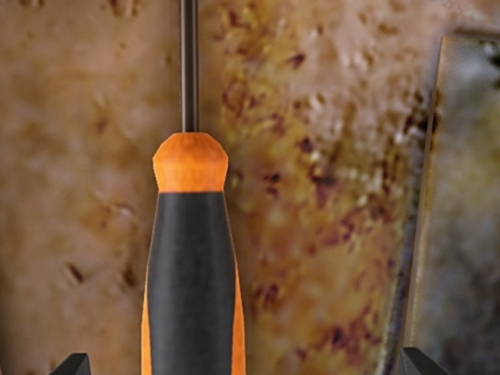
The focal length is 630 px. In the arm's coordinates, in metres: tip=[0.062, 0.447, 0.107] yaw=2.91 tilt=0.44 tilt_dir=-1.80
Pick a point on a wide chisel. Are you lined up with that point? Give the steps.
Wide chisel: pixel (478, 174)
Where the gripper would land: (239, 296)
Error right in the image ≈ 0.073 m
Error up in the image ≈ 0.035 m
Image right, in the arm's axes = (cos(yaw), sin(yaw)) = (cos(2.91), sin(2.91)) = (-0.973, 0.230)
Image up, in the arm's axes = (-sin(yaw), cos(yaw)) = (-0.230, -0.973)
Move = error right * image right + error up * image up = 0.073 * (-0.973, 0.230) + 0.035 * (-0.230, -0.973) = (-0.079, -0.017) m
Goal = tip + move = (0.062, 0.447) + (-0.079, -0.017) = (-0.017, 0.430) m
Length of the move = sqrt((-0.079)^2 + (-0.017)^2) = 0.081 m
Lined up (within 0.02 m)? 0.081 >= 0.02, so no
